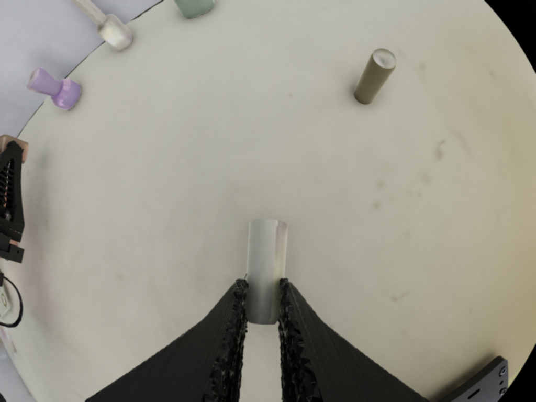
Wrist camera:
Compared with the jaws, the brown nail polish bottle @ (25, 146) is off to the left.
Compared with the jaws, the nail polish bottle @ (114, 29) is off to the left.
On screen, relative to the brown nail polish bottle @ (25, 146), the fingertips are lower.
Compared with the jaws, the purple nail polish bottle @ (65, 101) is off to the left.
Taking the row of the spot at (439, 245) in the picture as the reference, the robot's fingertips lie below it.
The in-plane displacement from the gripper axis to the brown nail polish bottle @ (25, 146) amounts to 23.5 cm left and 5.9 cm up.
